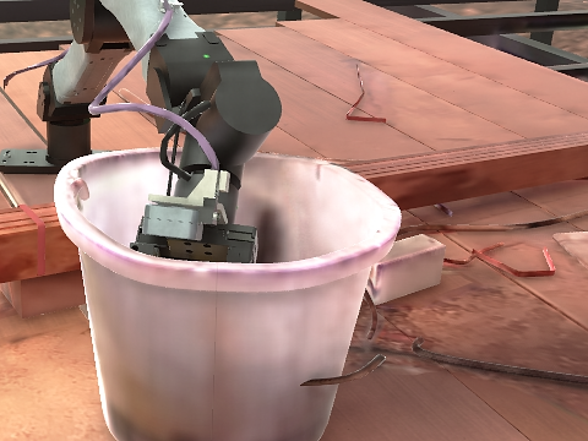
Estimate, in the real 3D scene, the distance from the surface at column 322, row 81 to the long thin curved strip at column 512, row 227. Answer in mm.
=> around 722 millimetres
What's nearer the camera in this picture, the long thin rod at column 479, row 365 or the long thin curved strip at column 512, row 227?
=> the long thin rod
Is the surface at column 566, row 69 nearer the camera than the surface at column 521, row 112 is? Yes or no?
=> no
